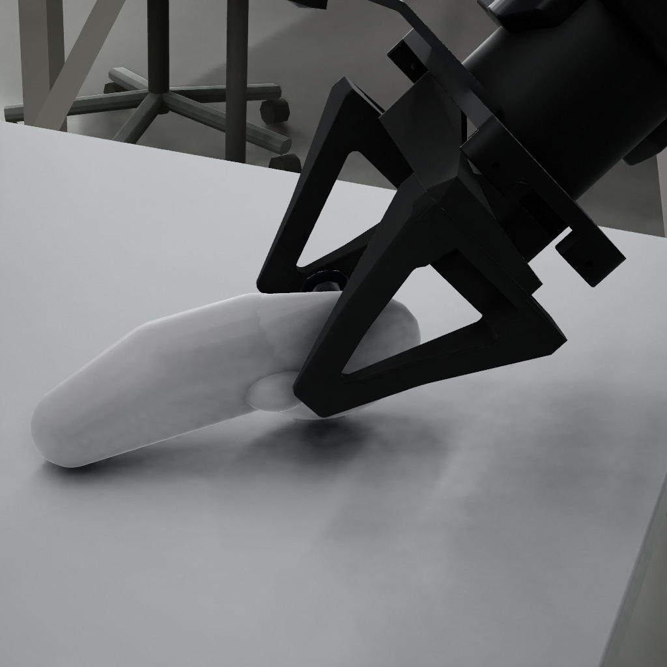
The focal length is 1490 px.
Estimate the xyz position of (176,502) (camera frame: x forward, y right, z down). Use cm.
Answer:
(46.8, -4.9, 5.3)

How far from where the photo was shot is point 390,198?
715 millimetres

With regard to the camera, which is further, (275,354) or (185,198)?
(185,198)

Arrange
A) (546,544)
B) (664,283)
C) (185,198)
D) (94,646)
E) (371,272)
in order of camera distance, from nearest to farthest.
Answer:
(94,646) < (371,272) < (546,544) < (664,283) < (185,198)

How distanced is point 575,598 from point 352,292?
0.361 ft

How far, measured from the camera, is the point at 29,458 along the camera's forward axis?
1.598ft

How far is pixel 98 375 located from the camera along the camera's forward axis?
18.43 inches

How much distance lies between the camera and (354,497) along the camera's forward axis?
1.557ft

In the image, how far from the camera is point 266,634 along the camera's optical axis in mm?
410

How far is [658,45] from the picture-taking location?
432 millimetres

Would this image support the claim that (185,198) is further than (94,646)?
Yes

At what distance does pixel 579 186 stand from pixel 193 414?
0.14m

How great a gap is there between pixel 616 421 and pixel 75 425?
0.628ft

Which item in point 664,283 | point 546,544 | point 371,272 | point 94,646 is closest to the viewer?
point 94,646

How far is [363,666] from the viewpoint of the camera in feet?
1.31

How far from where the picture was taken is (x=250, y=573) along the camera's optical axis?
1.428 feet

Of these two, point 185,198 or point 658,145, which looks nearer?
point 658,145

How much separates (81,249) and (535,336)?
268mm

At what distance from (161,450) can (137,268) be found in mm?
150

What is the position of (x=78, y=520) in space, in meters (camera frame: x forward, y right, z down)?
(0.456, -0.078, 0.057)

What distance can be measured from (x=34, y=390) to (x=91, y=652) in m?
0.15

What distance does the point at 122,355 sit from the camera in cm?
46.8

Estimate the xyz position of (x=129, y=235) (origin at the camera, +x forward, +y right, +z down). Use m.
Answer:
(0.660, -0.090, -0.044)
